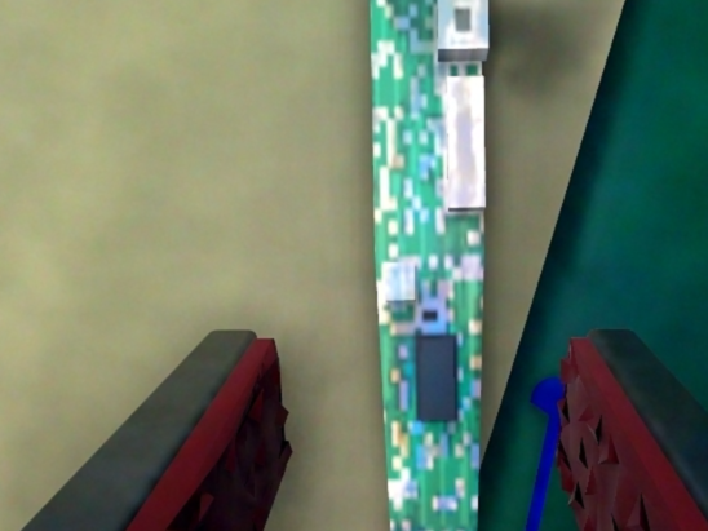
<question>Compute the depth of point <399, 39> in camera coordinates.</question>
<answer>Around 8.6 centimetres.</answer>
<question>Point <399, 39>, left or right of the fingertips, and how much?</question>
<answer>0.3 centimetres to the left.</answer>
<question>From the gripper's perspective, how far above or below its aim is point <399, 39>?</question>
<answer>4.0 centimetres up.</answer>
